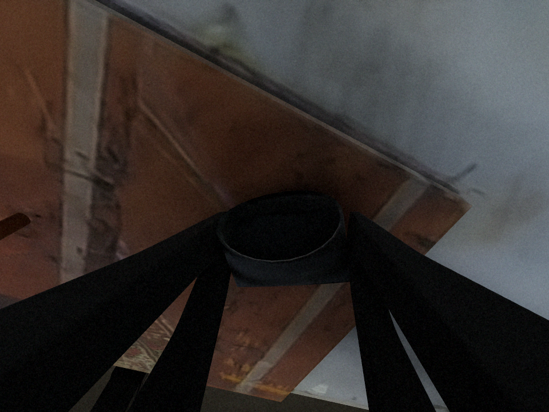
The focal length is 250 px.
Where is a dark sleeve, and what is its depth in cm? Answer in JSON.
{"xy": [271, 251], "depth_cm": 8.5}
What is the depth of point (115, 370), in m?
0.420
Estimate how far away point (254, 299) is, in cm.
12.2
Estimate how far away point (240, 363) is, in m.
0.150
